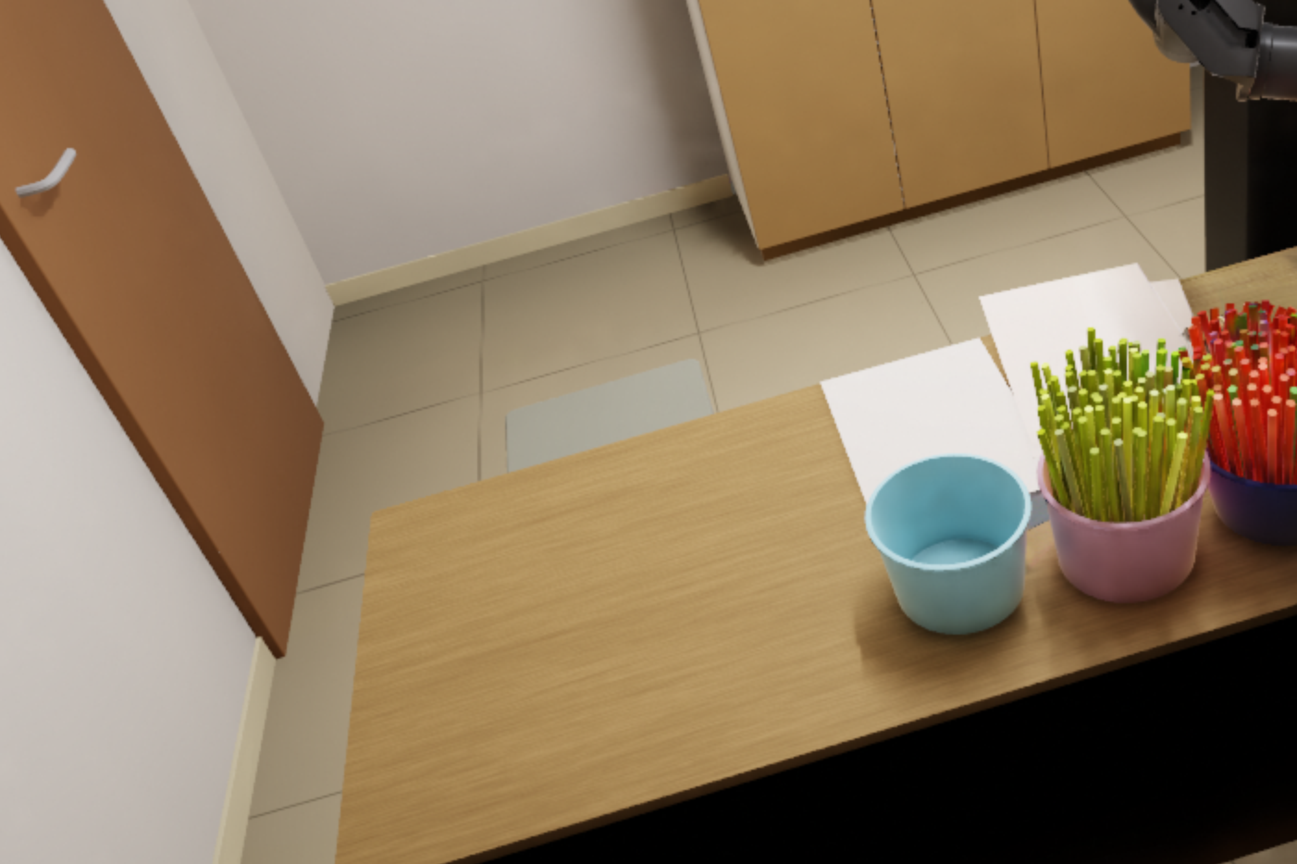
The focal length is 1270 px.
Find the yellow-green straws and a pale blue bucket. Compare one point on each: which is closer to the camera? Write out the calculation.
Yellow-green straws: at (1127, 474), depth ≈ 118.2 cm
Pale blue bucket: at (946, 513), depth ≈ 132.1 cm
Compare the depths: 118.2 < 132.1
Closer: yellow-green straws
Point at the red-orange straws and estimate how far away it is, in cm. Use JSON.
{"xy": [1272, 470], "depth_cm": 117.4}
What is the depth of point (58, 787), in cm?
172.3
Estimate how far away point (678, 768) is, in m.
1.175
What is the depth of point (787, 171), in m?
3.223
